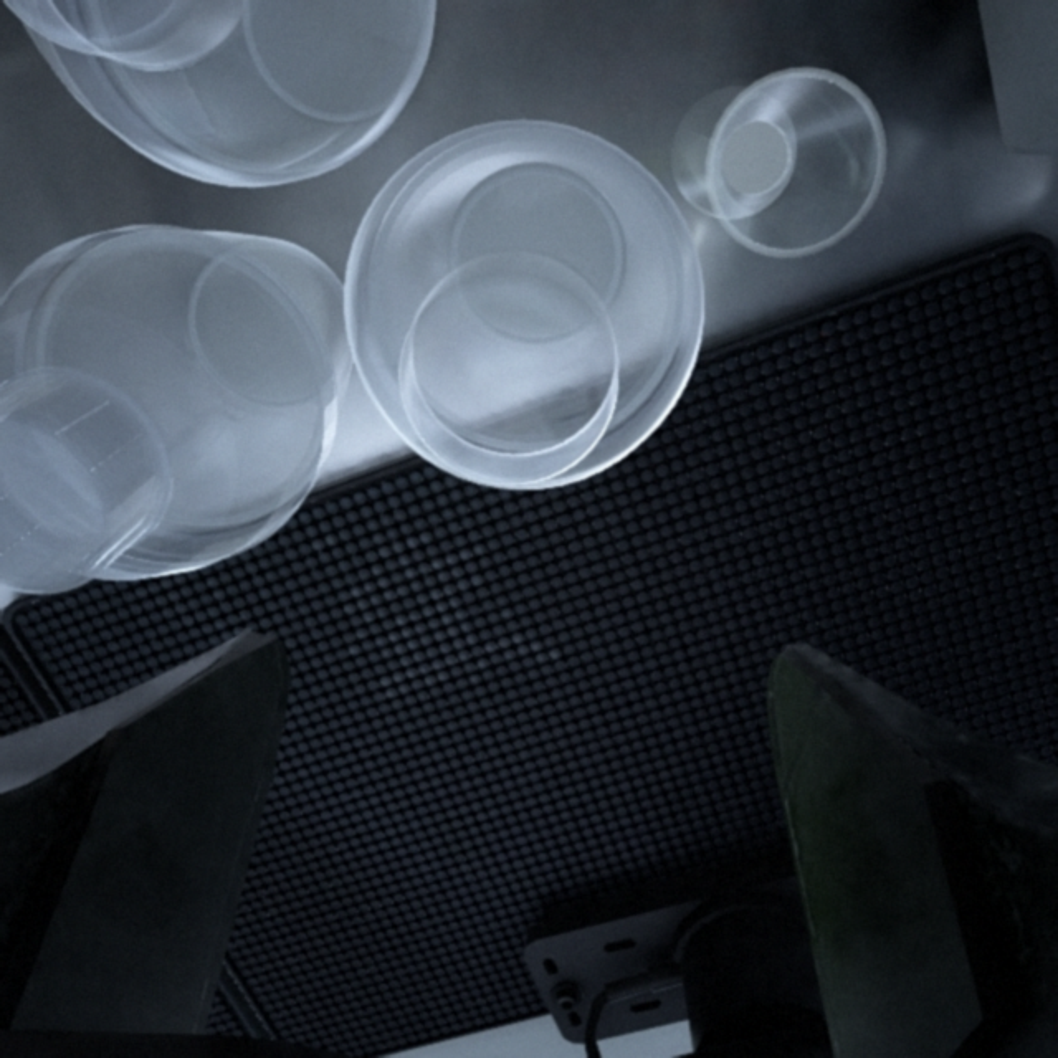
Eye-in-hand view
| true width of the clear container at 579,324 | 87 mm. |
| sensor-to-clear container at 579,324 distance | 183 mm. |
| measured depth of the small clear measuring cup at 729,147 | 307 mm. |
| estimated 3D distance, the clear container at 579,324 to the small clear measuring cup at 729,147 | 157 mm. |
